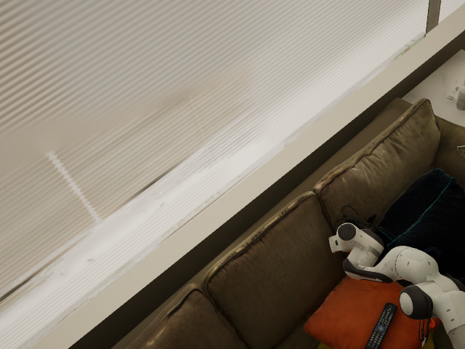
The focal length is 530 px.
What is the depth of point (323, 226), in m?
2.23
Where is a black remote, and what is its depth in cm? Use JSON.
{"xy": [375, 333], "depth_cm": 198.6}
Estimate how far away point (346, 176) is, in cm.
223.2
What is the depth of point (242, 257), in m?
2.07
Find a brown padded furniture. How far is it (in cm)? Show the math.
Position in the image: (275, 273)
Opposite edges: (227, 318), (332, 231)
Size in pixels = √((332 − 227)² + (318 − 231)²) = 136 px
True size ≈ 57.3 cm
Depth = focal length × true size / size in pixels = 530 × 57.3 / 136 = 223.3 cm
